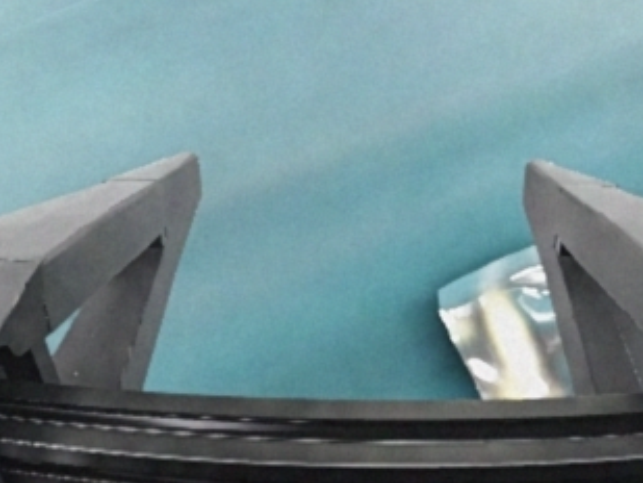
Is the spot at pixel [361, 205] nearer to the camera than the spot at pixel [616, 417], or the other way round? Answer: Closer: the spot at pixel [616, 417]
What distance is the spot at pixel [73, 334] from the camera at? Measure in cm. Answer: I'd estimate 14.0 cm.
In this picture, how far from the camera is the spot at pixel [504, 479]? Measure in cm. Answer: Roughly 8.3 cm.
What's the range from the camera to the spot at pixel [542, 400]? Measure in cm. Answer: 8.9 cm from the camera.
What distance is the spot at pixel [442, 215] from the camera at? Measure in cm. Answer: I'd say 29.2 cm.
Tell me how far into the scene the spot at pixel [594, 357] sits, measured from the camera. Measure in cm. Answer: It's roughly 12.6 cm from the lens.
